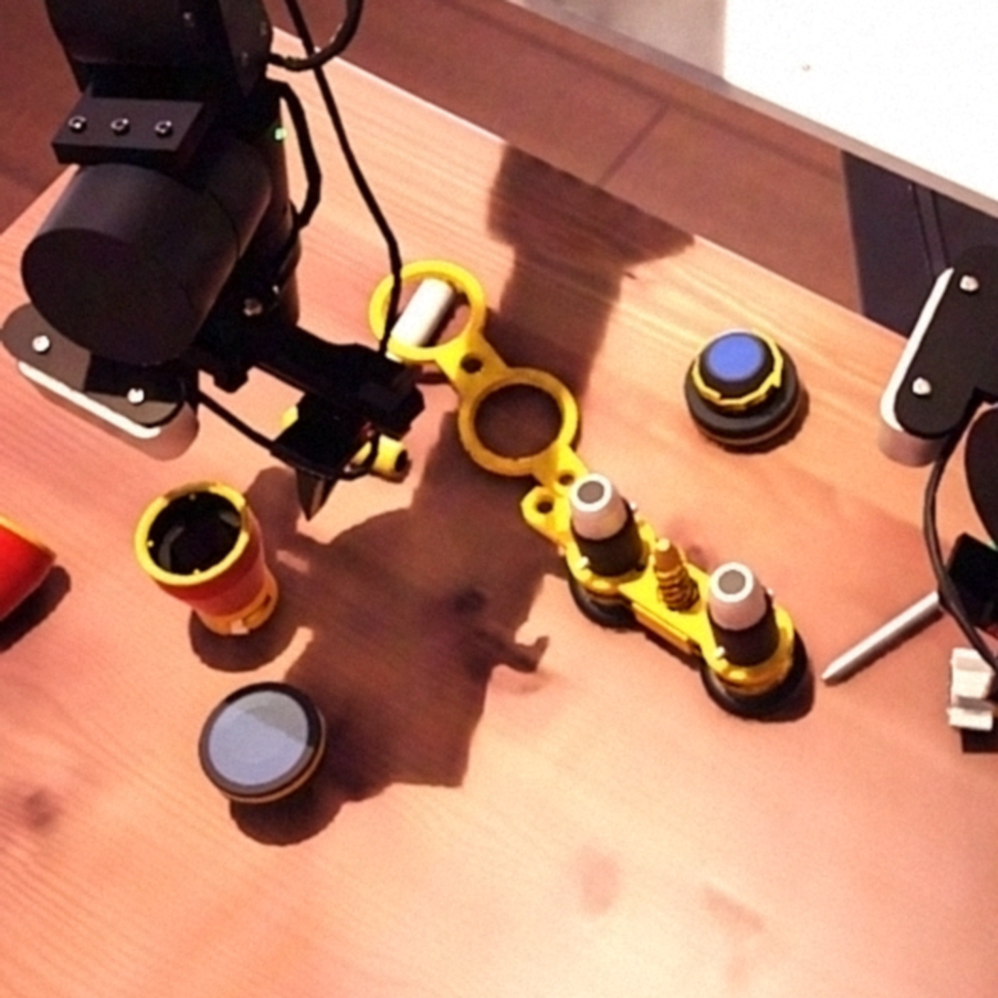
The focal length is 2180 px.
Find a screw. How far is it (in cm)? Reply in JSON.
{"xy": [672, 572], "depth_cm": 88.9}
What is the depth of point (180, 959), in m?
0.89
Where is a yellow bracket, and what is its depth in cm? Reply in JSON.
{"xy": [763, 640], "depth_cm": 88.0}
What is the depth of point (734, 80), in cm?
107.9
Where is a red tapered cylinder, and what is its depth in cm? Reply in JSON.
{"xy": [204, 521], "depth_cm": 94.9}
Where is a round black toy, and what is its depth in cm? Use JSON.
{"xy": [285, 751], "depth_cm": 89.4}
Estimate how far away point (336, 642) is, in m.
0.96
